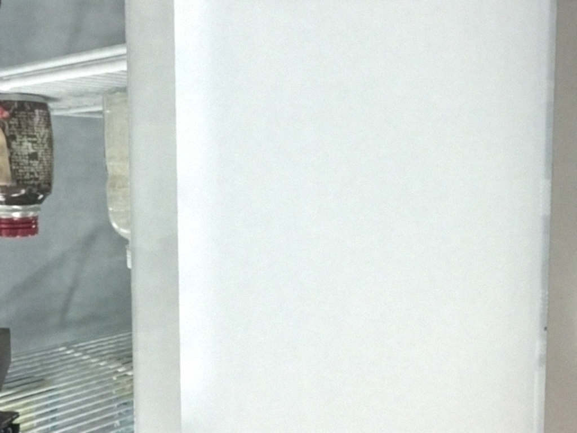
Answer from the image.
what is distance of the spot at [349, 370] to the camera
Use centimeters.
around 38.7 cm
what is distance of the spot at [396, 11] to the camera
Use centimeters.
around 40.5 cm
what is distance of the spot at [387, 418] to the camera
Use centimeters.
around 42.2 cm
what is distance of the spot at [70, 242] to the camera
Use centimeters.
around 80.7 cm
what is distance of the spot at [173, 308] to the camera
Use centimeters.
around 29.1 cm
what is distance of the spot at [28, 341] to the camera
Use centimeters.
around 77.3 cm
